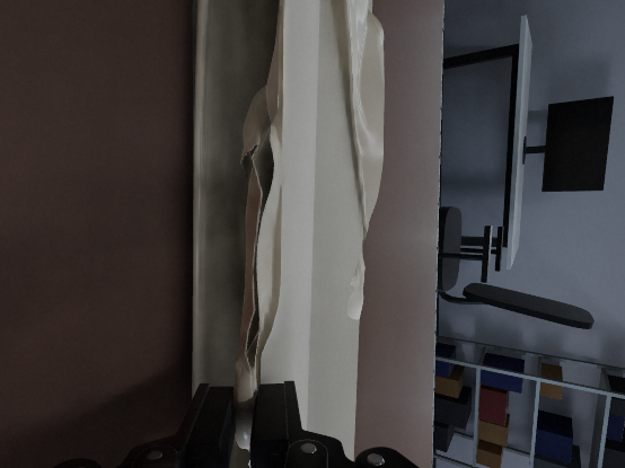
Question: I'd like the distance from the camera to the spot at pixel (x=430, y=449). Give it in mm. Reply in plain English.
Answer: The spot at pixel (x=430, y=449) has a depth from the camera of 731 mm.

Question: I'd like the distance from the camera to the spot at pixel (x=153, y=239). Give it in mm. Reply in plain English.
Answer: The spot at pixel (x=153, y=239) has a depth from the camera of 181 mm.

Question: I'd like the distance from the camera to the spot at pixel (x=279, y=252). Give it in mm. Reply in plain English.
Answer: The spot at pixel (x=279, y=252) has a depth from the camera of 184 mm.

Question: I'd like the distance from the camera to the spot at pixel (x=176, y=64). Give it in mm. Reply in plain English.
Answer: The spot at pixel (x=176, y=64) has a depth from the camera of 191 mm.

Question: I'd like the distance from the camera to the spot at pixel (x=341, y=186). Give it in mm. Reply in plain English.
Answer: The spot at pixel (x=341, y=186) has a depth from the camera of 322 mm.

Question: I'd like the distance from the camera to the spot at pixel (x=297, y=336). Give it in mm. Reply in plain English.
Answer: The spot at pixel (x=297, y=336) has a depth from the camera of 223 mm.

